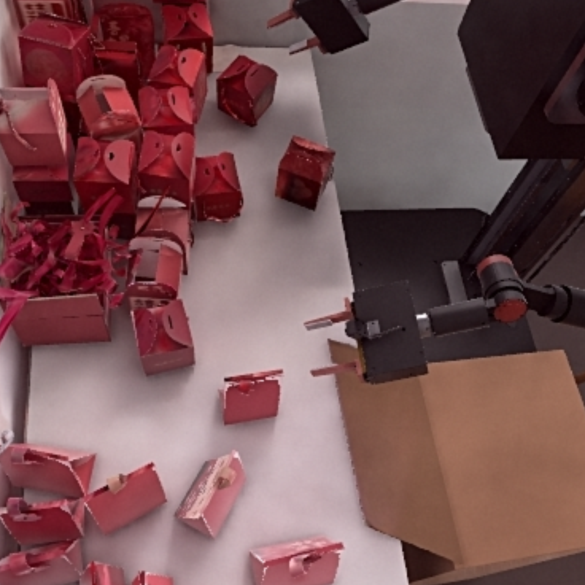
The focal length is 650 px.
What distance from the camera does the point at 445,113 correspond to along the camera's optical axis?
6.024 ft

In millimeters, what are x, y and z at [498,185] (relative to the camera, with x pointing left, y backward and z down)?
(-688, -2172, -355)

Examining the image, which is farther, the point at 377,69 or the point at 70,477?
the point at 377,69

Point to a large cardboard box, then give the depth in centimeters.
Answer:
(506, 484), 111.5 centimeters

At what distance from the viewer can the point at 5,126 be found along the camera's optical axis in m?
1.04

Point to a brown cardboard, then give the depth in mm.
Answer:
(382, 412), 1146 mm

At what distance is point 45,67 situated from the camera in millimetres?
1141

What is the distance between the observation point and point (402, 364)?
93.1cm

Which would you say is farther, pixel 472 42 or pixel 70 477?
pixel 472 42

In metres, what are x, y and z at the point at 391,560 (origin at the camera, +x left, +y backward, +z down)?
(-0.161, -1.031, 0.434)

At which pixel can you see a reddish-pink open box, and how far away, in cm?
[61, 320], 106.1 cm

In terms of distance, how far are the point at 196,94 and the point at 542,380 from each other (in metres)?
0.85

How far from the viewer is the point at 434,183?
83.53 inches

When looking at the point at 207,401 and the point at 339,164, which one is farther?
the point at 339,164

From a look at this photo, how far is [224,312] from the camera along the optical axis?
1.21m

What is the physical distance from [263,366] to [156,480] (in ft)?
0.98

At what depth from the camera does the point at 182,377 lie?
113.6 cm

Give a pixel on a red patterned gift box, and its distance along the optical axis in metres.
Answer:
(313, 174), 1.263 metres

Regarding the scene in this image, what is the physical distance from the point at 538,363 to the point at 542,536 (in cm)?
32.3

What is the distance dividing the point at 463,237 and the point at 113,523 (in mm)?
1294

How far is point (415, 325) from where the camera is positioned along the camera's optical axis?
0.95 meters
